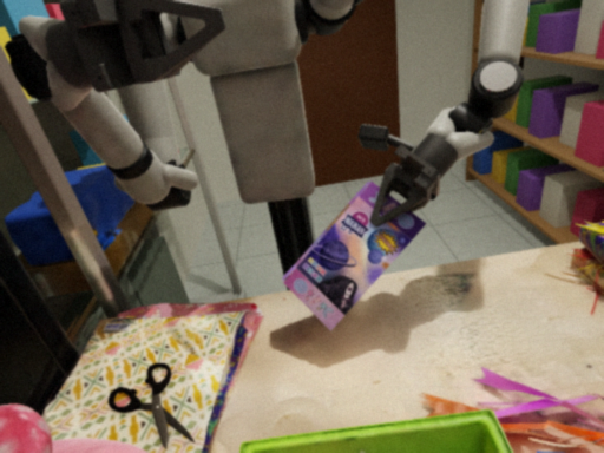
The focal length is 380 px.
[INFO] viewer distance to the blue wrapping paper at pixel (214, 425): 50cm
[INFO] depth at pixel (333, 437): 40cm
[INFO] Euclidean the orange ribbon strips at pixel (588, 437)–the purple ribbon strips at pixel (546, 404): 5cm
